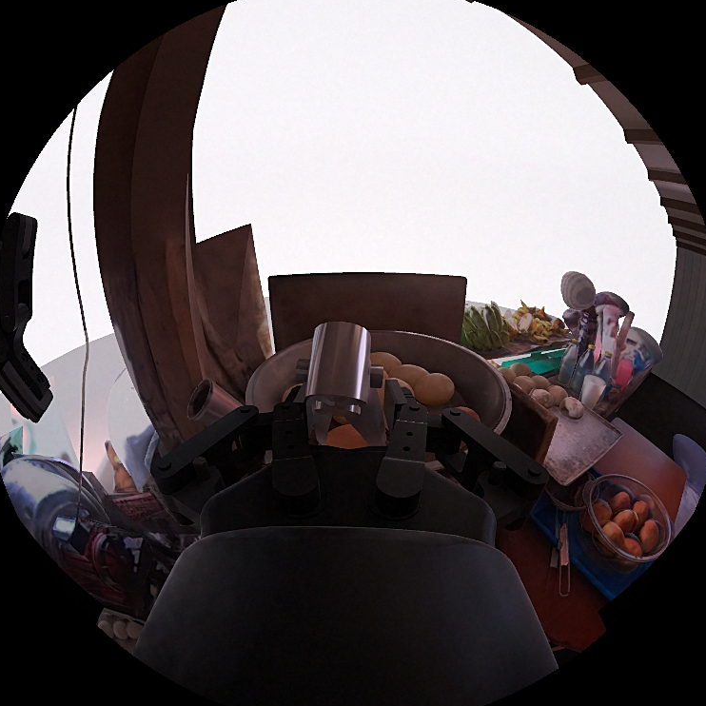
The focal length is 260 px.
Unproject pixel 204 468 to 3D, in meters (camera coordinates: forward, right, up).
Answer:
(0.070, -0.050, -0.039)

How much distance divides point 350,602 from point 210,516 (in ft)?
0.175

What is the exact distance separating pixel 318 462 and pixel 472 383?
1.260 ft

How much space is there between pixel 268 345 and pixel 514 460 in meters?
0.460

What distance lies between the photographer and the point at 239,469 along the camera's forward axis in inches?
3.72

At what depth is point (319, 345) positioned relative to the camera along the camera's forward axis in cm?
4.8

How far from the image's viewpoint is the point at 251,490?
63 millimetres

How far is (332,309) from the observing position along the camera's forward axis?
566 millimetres

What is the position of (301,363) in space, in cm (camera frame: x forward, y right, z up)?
(5.3, -1.1, -0.2)

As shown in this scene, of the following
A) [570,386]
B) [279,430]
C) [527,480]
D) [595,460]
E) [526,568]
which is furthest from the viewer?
[570,386]

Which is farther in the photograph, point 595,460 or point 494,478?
point 595,460

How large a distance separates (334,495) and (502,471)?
5.5cm

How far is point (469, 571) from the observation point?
0.071 feet

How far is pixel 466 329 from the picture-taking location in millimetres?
676

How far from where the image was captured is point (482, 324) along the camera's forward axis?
661 millimetres

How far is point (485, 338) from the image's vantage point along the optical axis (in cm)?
65.2

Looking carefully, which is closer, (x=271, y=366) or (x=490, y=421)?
(x=490, y=421)

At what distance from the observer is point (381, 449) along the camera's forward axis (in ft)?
0.286

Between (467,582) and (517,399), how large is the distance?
1.322 feet

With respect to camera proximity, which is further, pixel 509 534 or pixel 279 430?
pixel 509 534

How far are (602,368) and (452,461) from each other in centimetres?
85.1

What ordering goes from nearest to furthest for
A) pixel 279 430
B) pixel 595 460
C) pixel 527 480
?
pixel 527 480 → pixel 279 430 → pixel 595 460

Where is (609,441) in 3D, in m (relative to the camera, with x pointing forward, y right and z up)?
(0.387, 0.643, -0.222)
